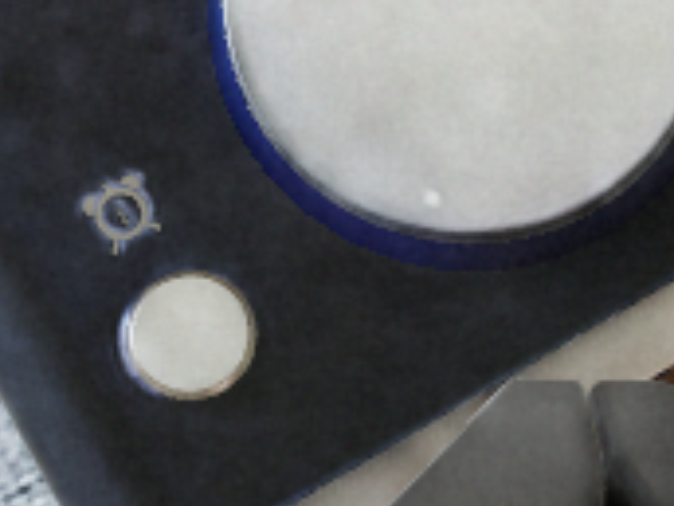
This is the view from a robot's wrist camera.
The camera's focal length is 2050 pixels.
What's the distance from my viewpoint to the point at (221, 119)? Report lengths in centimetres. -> 16.6 centimetres
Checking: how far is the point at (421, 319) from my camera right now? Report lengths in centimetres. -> 16.2 centimetres
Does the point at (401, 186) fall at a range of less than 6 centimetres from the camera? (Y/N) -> N
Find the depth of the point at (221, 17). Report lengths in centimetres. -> 16.7 centimetres
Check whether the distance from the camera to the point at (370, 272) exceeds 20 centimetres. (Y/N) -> N
